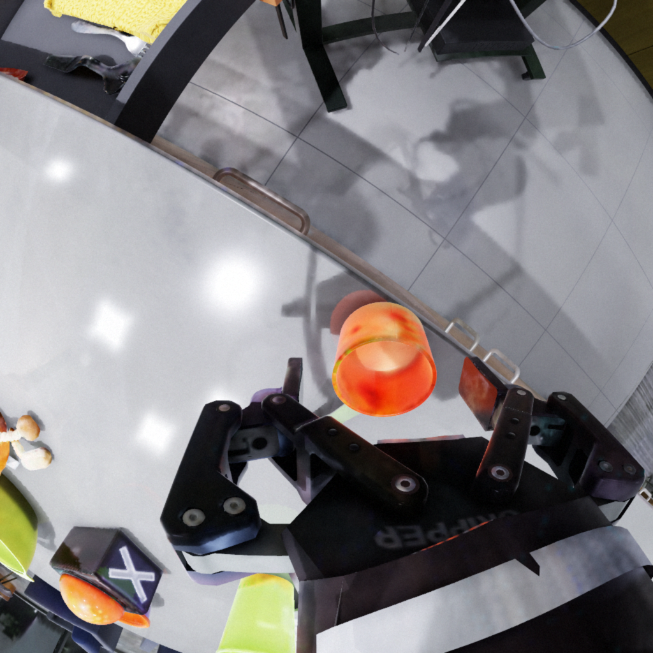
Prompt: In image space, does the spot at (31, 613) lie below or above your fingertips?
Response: below

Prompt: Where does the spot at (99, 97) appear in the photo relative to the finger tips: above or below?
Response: above

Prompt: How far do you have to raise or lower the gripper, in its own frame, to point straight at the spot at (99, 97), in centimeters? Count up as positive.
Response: +24.5

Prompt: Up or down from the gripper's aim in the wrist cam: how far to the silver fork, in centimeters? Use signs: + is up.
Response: +30.8

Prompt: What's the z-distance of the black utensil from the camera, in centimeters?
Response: 24.5

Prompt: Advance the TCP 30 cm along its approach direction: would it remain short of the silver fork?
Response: no

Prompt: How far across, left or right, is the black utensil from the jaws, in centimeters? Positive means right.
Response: -26.7

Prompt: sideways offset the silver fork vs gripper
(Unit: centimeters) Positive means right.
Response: -25.3

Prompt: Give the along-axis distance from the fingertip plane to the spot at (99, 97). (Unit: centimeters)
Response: 18.5

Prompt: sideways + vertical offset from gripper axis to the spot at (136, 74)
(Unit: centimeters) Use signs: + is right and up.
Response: [-19.9, +22.3]

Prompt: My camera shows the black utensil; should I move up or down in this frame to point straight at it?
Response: up

